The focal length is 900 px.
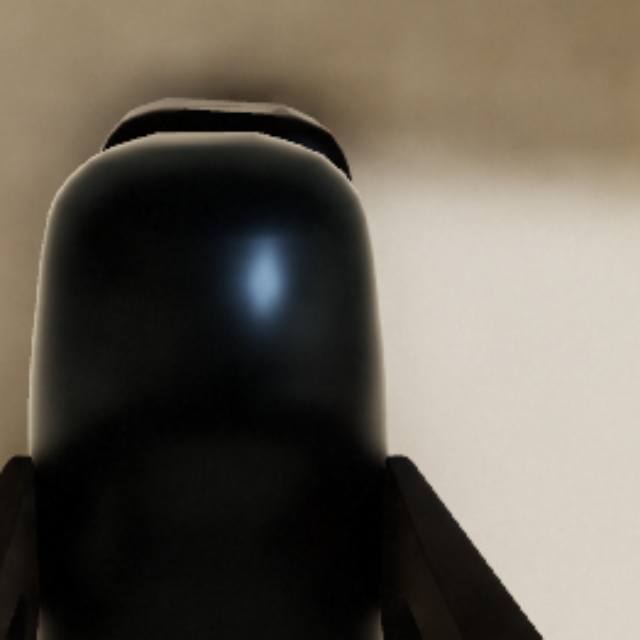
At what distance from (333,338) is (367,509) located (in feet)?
0.081

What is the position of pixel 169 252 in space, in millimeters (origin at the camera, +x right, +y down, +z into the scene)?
(-16, -7, 94)

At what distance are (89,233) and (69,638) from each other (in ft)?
0.169

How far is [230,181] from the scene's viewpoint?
0.313ft

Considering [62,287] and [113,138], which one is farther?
[113,138]

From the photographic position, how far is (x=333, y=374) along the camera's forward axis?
0.331ft

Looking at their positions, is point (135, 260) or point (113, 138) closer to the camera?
point (135, 260)

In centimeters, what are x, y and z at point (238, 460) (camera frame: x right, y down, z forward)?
(-0.9, 1.5, 10.1)

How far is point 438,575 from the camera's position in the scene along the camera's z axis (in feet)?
0.316

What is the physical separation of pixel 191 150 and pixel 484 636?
5.4cm

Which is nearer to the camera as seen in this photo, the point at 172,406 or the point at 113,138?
the point at 172,406

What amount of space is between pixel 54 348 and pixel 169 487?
0.78 inches

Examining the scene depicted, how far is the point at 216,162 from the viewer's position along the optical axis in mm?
96

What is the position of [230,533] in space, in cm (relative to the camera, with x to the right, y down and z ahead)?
(-1.1, 2.4, 10.7)

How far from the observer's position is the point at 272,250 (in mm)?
96

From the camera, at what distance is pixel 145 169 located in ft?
0.312

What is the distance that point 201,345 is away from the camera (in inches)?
3.75

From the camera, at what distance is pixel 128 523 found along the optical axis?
106mm

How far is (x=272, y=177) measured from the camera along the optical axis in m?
0.097

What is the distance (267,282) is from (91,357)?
2.1 centimetres
